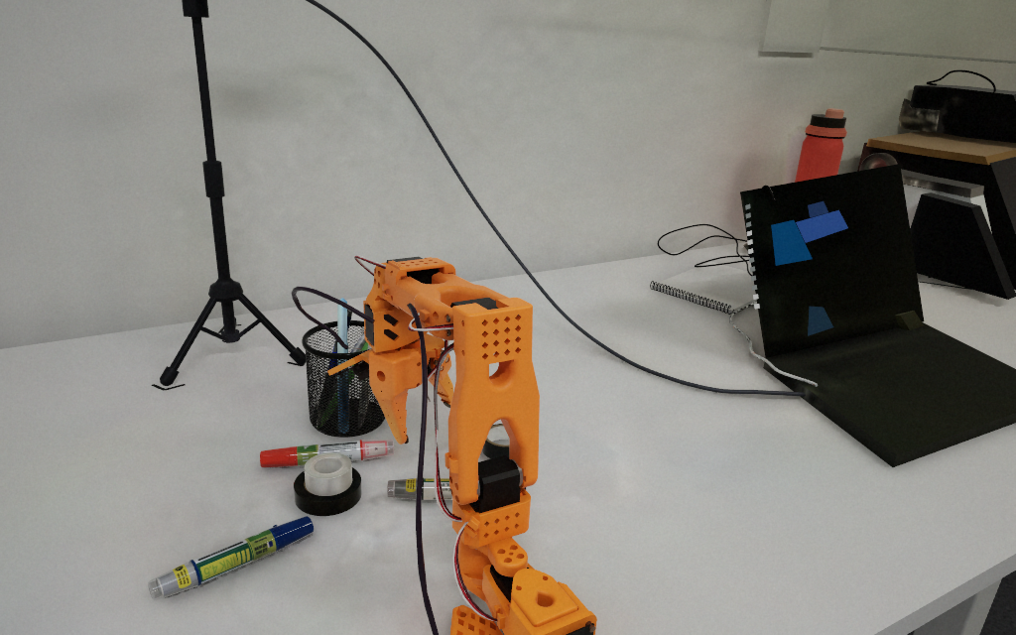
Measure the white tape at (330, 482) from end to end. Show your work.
Actual size ≈ 4.2 cm
Opposite edges: (304, 474), (352, 474)
Apparent size = 352 - 304 = 48 px
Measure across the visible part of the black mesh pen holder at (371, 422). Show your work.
Actual size ≈ 12.7 cm
Opposite edges: (314, 326), (353, 436)
Apparent size = sqrt((353 - 314)^2 + (436 - 326)^2) = 117 px
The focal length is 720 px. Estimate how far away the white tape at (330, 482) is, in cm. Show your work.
Distance = focal length * actual size / apparent size = 720 * 4.2 / 48 = 63.0 cm
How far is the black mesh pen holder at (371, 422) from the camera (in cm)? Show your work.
Distance = focal length * actual size / apparent size = 720 * 12.7 / 117 = 78.2 cm
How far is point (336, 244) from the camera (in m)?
1.11
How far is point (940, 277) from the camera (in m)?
1.34
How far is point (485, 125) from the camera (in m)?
1.16
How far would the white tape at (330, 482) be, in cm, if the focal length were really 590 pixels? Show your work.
Distance = focal length * actual size / apparent size = 590 * 4.2 / 48 = 51.6 cm
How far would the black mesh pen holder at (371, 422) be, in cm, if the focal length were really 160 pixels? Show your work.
Distance = focal length * actual size / apparent size = 160 * 12.7 / 117 = 17.4 cm
